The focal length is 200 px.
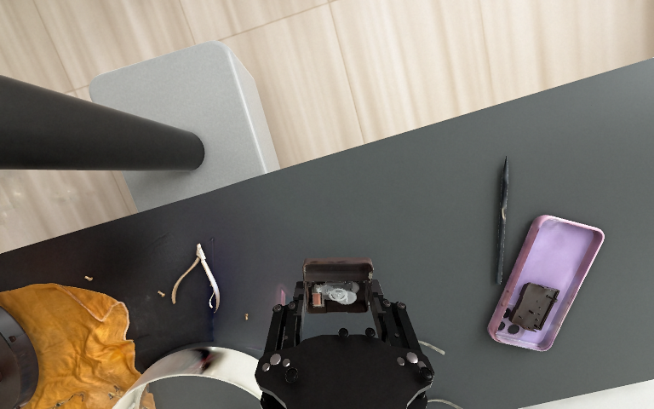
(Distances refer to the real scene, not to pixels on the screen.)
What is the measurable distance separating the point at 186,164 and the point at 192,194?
0.407 feet

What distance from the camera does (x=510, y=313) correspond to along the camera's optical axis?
24.3 cm

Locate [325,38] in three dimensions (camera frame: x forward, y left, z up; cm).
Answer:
(82.5, 0.5, 68.9)

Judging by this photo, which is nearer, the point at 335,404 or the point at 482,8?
the point at 335,404

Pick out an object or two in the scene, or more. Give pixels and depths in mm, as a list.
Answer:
- dark plastic cover [532, 296]: 237 mm
- metal nippers [204, 264]: 234 mm
- purple phone case [553, 248]: 230 mm
- dark clock movement [338, 285]: 159 mm
- dark pointed rod [502, 221]: 222 mm

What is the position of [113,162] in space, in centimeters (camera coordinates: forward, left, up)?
(38.9, 41.9, 8.3)

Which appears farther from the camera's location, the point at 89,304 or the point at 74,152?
the point at 74,152

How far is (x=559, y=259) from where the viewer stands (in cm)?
23.2

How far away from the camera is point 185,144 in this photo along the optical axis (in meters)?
0.553

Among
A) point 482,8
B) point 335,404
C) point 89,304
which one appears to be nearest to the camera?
point 335,404

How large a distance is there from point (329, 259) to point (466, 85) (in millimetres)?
1064

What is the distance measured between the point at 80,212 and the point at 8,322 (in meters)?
1.069

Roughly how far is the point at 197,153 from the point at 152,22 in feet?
2.350

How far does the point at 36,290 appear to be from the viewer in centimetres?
24.7

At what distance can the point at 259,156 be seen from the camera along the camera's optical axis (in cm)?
64.2

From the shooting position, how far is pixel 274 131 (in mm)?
886

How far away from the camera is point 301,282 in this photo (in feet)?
0.547

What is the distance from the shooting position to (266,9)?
810 millimetres
